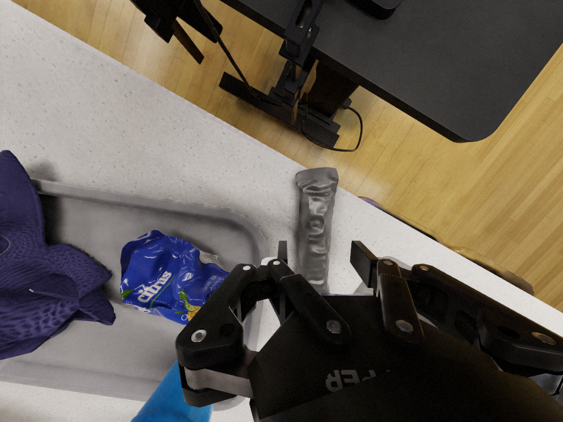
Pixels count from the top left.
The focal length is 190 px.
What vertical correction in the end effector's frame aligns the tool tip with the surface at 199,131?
0.109 m up.

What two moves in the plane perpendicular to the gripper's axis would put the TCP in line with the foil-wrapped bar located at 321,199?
0.008 m to the right, 0.039 m up.

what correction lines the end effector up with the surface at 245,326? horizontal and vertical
0.081 m to the left, 0.135 m down.

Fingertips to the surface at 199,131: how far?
0.171 m.

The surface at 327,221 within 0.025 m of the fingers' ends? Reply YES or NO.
NO.

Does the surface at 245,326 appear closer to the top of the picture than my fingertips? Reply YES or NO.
NO.

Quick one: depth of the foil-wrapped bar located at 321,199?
0.194 m.

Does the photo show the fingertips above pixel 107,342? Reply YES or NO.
YES.

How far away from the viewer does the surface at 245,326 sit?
0.249 m.

